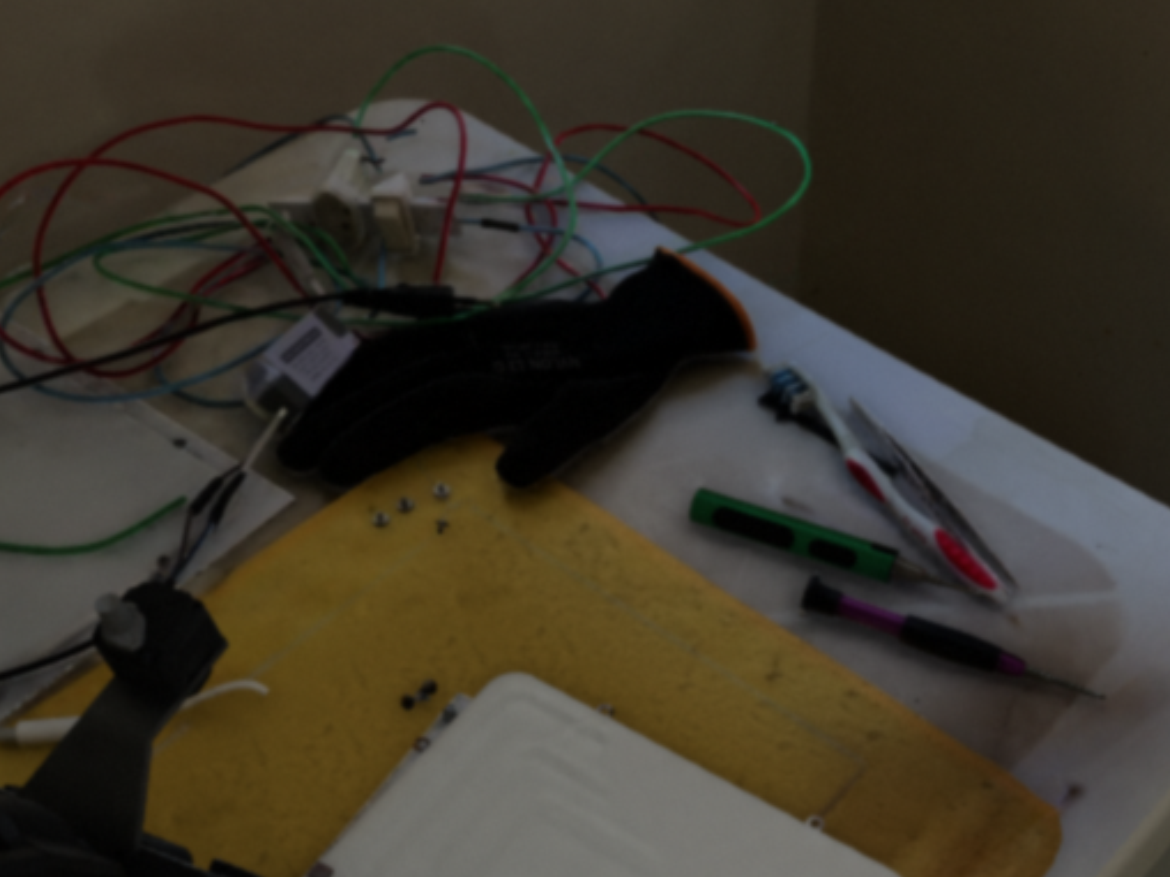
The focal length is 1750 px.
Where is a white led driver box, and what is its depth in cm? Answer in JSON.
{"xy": [321, 337], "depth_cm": 82.2}
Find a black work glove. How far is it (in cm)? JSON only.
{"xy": [494, 353], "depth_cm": 83.7}
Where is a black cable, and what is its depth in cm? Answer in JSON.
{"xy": [438, 302], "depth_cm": 84.5}
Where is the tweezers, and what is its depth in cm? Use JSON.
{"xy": [899, 452], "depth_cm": 82.5}
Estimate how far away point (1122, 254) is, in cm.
152.6
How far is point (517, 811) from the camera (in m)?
0.668
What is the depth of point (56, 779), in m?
0.525
